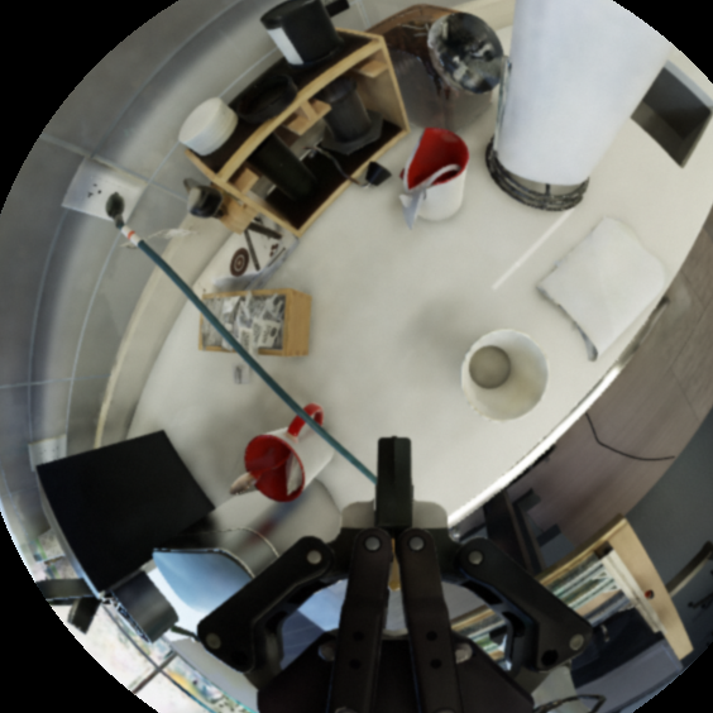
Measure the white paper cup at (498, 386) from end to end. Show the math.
Real size ≈ 9.0 cm
Edges: (483, 418), (525, 333)
Size in the image = √((525 − 483)² + (418 − 333)²) = 95 px
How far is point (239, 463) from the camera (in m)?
0.457
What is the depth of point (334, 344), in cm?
41.0
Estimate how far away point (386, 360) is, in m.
0.398
